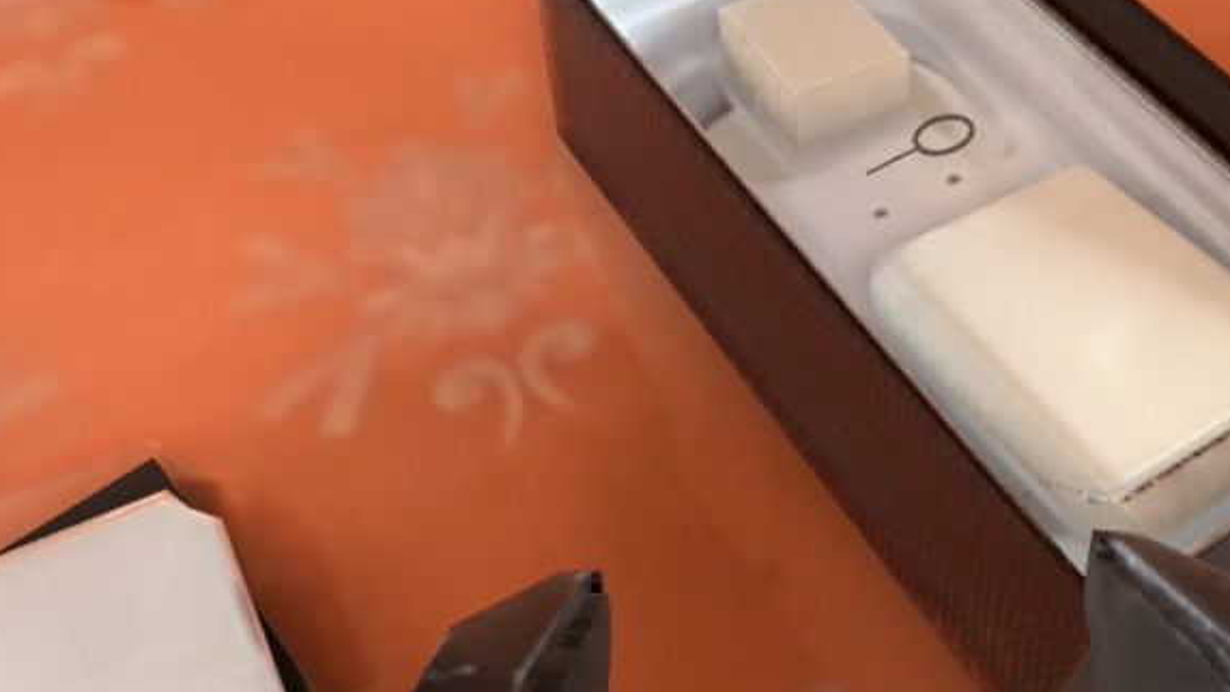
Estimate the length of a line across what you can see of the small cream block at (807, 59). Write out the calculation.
Real size ≈ 3.5 cm
Opposite edges: (740, 85), (888, 30)
Size in the image = √((888 - 740)² + (85 - 30)²) = 158 px
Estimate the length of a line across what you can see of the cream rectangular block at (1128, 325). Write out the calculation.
Real size ≈ 5.4 cm
Opposite edges: (1002, 446), (1204, 253)
Size in the image = √((1204 - 1002)² + (446 - 253)²) = 279 px
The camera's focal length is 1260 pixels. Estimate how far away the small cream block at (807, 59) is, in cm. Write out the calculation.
Distance = focal length × real size / size in the image = 1260 × 3.5 / 158 = 27.9 cm
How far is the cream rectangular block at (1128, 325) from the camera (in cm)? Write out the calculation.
Distance = focal length × real size / size in the image = 1260 × 5.4 / 279 = 24.4 cm
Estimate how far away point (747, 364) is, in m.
0.267
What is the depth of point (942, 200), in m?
0.268
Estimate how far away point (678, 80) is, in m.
0.288
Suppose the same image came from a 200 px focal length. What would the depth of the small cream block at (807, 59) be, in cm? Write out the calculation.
Distance = focal length × real size / size in the image = 200 × 3.5 / 158 = 4.4 cm
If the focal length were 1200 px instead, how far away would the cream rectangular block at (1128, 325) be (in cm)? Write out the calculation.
Distance = focal length × real size / size in the image = 1200 × 5.4 / 279 = 23.2 cm
